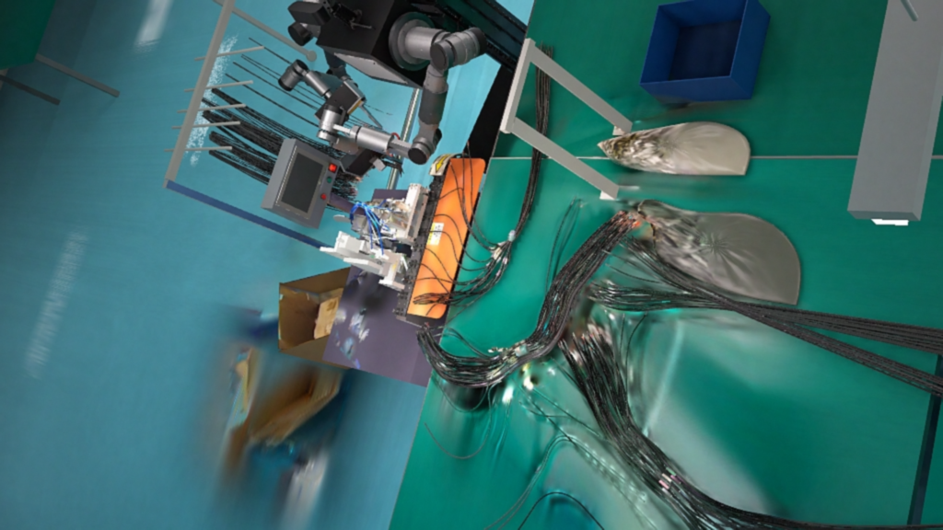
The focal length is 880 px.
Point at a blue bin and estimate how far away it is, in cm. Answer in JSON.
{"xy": [683, 54], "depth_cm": 226.9}
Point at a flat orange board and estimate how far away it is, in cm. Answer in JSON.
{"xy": [427, 287], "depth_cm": 261.1}
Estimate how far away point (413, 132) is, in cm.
394.1
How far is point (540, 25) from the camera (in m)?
2.662
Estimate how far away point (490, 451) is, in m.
2.296
